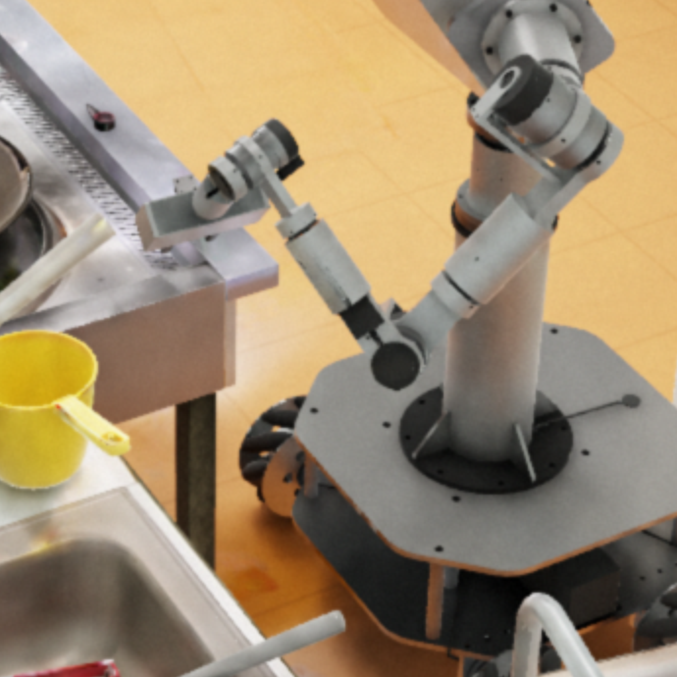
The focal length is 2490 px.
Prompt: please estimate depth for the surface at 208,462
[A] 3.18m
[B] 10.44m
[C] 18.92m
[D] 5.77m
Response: A

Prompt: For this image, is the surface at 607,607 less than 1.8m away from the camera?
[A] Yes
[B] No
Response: B

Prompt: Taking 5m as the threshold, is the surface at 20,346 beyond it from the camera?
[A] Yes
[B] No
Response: B

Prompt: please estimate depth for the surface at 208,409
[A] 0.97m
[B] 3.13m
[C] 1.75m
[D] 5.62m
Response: B

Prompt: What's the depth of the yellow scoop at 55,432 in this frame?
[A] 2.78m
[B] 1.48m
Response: A

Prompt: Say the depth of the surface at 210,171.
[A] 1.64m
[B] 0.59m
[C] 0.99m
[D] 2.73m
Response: D

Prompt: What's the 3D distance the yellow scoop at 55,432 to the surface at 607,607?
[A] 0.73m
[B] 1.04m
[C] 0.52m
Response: B

